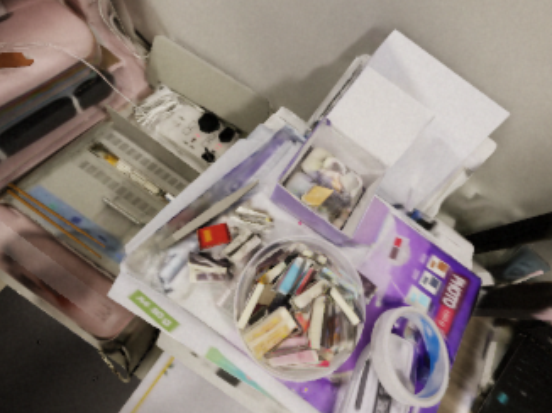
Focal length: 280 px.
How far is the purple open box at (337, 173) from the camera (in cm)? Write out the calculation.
Real span ~ 20.0 cm
Endpoints: (305, 223), (397, 86)
Span in pixels = sqrt((397 - 305)**2 + (223 - 86)**2) = 165 px
Depth = focal length * real span / span in pixels = 280 * 20.0 / 165 = 33.9 cm
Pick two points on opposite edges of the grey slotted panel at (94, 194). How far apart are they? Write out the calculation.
Real span ~ 26.1 cm
Endpoints: (59, 239), (145, 132)
Span in pixels = sqrt((145 - 59)**2 + (239 - 132)**2) = 137 px
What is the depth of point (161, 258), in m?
0.275
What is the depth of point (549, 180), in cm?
44.1
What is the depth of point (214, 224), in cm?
30.3
